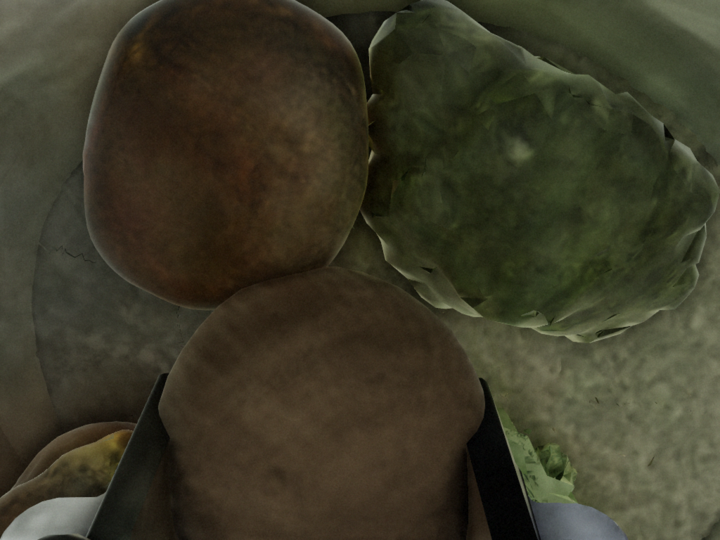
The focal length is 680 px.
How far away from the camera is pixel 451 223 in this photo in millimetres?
107

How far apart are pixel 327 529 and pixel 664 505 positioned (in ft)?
0.364

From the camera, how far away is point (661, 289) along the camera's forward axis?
0.399 feet

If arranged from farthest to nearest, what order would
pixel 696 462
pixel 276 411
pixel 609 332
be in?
pixel 696 462 > pixel 609 332 > pixel 276 411

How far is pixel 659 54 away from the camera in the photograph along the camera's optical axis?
121 mm

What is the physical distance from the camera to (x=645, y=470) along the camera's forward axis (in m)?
0.164

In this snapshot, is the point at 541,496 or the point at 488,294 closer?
the point at 488,294

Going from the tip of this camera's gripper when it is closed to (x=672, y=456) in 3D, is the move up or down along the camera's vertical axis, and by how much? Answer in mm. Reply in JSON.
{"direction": "down", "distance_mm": 19}

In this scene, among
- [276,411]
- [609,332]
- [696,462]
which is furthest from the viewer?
[696,462]

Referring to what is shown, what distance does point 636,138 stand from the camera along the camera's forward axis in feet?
0.328

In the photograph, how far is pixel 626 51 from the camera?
12.5 cm

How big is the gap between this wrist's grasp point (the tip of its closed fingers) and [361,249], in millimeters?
37

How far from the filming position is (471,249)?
10.8 centimetres

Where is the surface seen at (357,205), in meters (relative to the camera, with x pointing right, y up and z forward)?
(0.000, 0.011, 0.112)

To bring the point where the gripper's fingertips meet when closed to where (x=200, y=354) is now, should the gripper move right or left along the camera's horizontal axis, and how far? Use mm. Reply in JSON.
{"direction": "left", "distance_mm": 18}

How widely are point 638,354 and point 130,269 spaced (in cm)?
11.1

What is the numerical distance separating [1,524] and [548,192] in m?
0.118

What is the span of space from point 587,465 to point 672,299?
0.184ft

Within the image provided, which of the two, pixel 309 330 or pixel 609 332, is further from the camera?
pixel 609 332

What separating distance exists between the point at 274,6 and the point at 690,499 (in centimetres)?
14.7

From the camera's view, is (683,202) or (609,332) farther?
(609,332)

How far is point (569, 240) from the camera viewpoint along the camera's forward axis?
0.105m

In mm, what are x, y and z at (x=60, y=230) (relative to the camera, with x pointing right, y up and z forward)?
(-65, 8, 148)

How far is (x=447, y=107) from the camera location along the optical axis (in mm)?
103

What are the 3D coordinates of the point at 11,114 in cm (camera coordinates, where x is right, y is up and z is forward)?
(-6.4, 2.8, 12.5)

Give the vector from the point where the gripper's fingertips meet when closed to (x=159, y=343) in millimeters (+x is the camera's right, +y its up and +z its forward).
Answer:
(-41, 9, 35)
